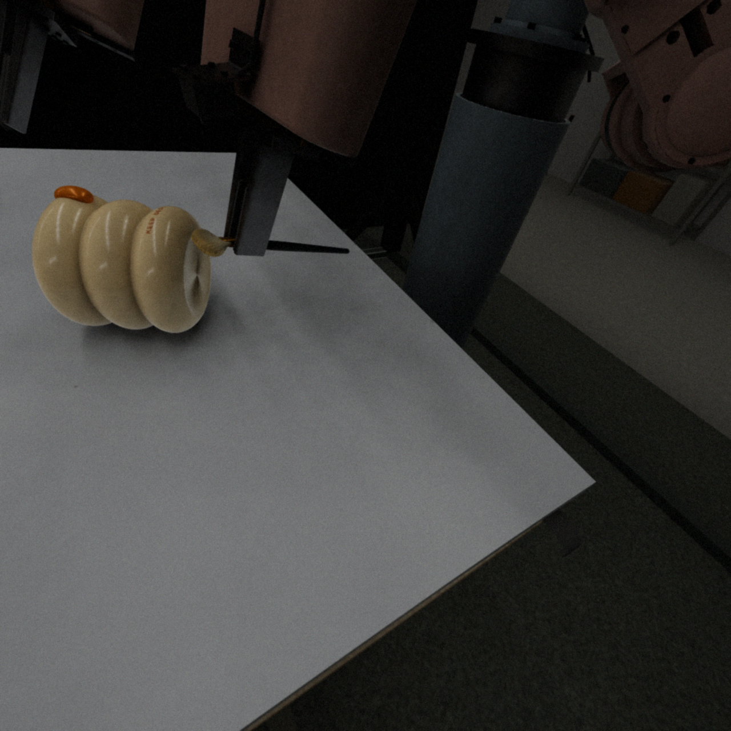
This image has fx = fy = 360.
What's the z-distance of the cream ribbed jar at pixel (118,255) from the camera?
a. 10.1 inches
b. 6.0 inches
a

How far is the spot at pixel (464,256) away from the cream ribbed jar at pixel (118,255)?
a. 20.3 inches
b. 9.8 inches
a

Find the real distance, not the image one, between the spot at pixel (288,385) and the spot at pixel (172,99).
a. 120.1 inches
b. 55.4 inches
b

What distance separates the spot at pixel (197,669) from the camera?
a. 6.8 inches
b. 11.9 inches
a

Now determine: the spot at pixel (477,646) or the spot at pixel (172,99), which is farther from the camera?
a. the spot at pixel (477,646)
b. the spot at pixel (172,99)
b

